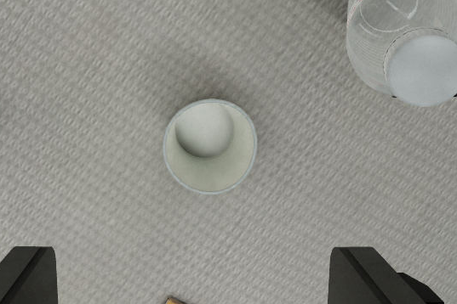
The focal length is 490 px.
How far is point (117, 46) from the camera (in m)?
0.43
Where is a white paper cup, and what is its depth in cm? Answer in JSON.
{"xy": [223, 149], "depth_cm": 43.8}
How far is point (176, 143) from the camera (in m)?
0.43
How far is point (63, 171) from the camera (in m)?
0.45
